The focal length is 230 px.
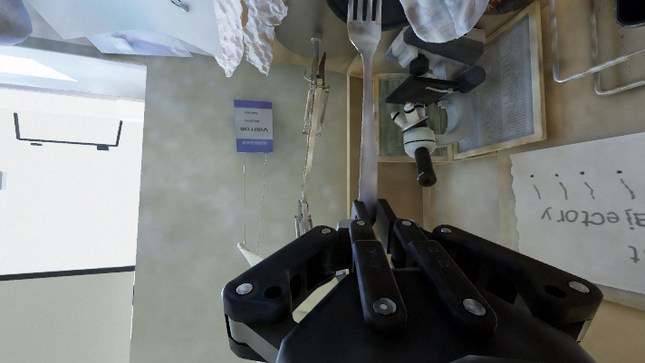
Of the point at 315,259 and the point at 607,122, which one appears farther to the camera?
the point at 607,122

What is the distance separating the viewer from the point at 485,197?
1.637 feet

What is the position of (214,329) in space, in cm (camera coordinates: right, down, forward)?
(-26.3, 36.2, 57.5)

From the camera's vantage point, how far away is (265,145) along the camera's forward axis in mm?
637

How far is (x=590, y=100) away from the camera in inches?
12.47

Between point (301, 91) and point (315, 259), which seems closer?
point (315, 259)

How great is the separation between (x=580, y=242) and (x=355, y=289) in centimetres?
43.3

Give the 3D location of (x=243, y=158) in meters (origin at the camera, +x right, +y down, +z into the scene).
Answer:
(-0.207, -0.059, 0.623)

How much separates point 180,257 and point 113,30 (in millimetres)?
475

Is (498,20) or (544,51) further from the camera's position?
(498,20)

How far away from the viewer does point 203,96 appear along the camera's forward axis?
608mm

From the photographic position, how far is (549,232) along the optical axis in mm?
354

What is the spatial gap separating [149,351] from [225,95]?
63.4cm

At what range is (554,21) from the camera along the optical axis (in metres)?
0.272

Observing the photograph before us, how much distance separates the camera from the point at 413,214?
626 millimetres

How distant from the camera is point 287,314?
77mm

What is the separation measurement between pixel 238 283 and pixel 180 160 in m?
0.599
